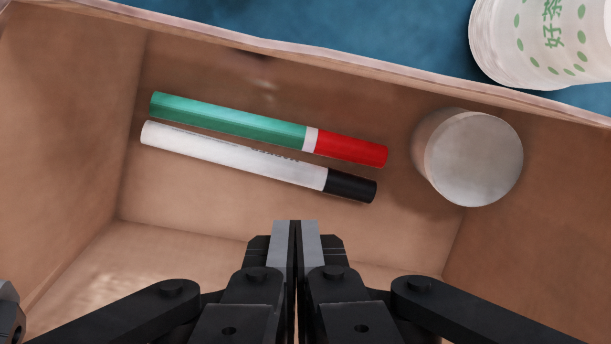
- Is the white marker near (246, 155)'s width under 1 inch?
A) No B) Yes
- B) Yes
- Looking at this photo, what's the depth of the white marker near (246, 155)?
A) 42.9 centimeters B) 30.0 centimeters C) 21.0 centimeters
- B) 30.0 centimeters
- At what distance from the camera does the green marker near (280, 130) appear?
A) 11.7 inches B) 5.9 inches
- A) 11.7 inches
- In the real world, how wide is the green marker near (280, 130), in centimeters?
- 1.5 centimeters
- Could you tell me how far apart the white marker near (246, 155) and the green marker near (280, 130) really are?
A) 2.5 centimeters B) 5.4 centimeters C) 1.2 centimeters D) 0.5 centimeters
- A) 2.5 centimeters
